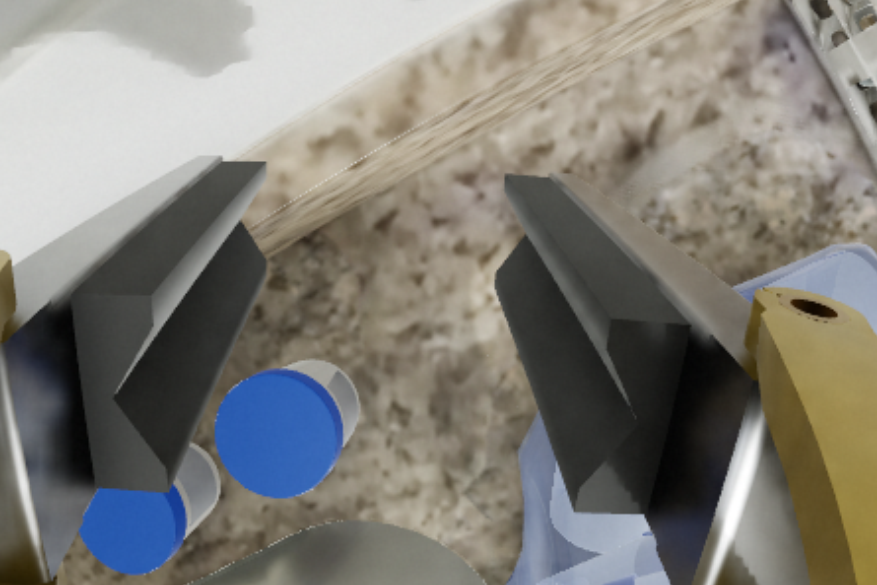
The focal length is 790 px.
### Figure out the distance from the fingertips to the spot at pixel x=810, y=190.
About 23.3cm

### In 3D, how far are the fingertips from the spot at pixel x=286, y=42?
About 7.2cm

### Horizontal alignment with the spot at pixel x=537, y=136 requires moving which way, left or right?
Right

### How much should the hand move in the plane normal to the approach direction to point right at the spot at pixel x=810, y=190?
Right 17.0cm / down 1.6cm

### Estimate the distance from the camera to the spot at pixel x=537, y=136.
About 28.9cm

